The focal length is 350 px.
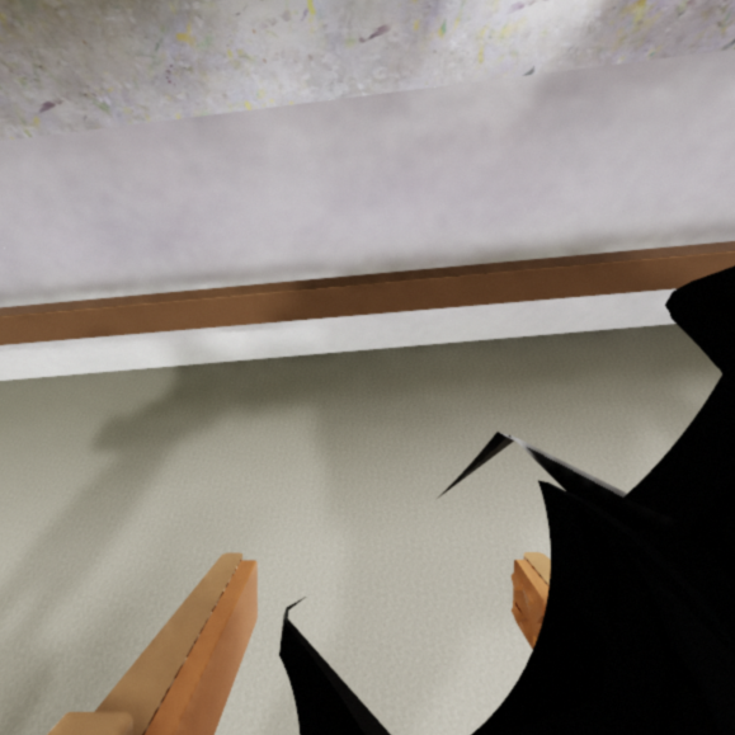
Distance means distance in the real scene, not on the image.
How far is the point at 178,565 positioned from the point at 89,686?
0.581ft

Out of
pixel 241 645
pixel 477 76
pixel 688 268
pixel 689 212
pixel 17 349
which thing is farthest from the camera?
pixel 17 349

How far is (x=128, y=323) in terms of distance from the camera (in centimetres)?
63.2

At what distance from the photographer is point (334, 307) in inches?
24.66

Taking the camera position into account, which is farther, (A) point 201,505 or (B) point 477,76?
(A) point 201,505

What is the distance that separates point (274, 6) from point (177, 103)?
0.19 m

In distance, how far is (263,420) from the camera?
0.80 metres

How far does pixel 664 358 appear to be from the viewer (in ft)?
2.73

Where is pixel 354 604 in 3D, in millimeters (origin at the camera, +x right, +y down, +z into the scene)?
(-22, 375, 567)

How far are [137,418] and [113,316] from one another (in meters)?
0.31

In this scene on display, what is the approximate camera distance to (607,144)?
0.57m

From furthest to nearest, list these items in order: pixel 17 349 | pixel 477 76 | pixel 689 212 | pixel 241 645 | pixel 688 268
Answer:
pixel 17 349 → pixel 689 212 → pixel 688 268 → pixel 477 76 → pixel 241 645

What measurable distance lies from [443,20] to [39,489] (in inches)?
43.07

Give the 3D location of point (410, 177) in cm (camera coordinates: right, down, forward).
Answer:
(7.2, -32.3, 59.1)

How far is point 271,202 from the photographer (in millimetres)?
609

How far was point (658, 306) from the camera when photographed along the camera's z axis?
852 mm

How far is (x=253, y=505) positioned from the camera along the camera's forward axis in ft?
2.22

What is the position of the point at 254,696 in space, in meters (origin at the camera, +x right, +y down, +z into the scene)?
(-0.162, 0.465, 0.505)

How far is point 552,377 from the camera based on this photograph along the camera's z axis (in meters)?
0.82

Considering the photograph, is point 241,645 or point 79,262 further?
point 79,262

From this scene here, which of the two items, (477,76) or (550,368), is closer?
(477,76)

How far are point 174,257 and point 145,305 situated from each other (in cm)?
13.4

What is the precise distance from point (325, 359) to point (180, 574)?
0.53m
